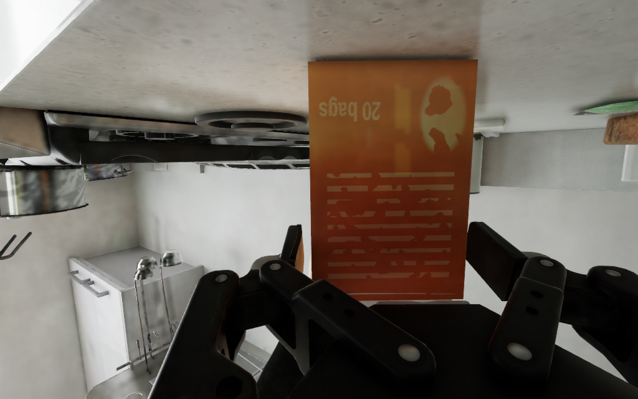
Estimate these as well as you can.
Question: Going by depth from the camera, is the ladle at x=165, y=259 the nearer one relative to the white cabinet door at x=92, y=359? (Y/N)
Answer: Y

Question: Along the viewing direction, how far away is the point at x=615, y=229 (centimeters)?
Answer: 49.3 centimeters or so.

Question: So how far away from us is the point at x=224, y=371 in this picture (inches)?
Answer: Somewhere near 2.7 inches.

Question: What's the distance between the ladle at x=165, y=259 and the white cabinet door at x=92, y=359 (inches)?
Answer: Close to 32.1 inches.

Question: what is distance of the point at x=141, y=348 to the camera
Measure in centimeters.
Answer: 110.0 centimeters from the camera.

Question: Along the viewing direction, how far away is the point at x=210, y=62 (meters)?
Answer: It's about 0.124 meters away.

